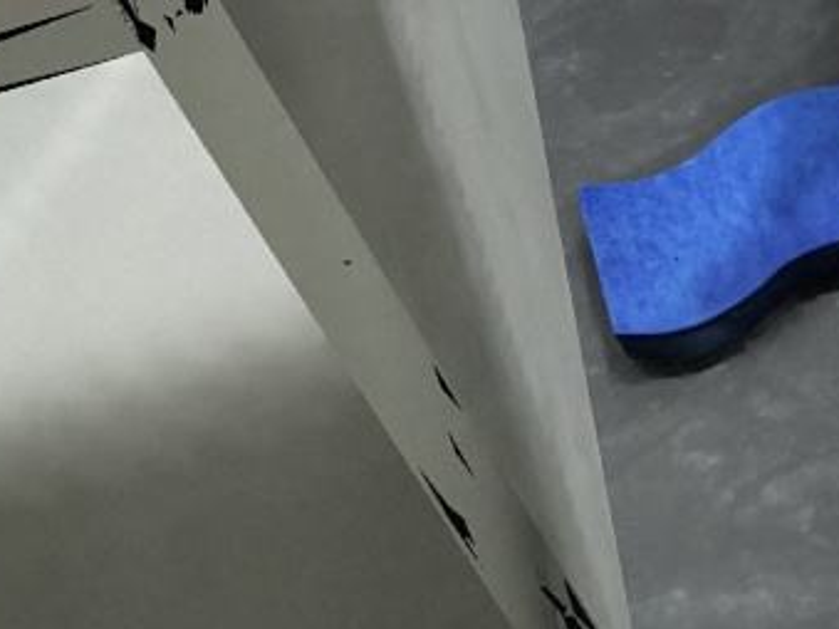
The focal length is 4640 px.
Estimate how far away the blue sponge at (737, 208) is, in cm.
179.3
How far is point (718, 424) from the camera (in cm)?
169.8
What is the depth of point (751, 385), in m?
1.701
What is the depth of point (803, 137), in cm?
171.6
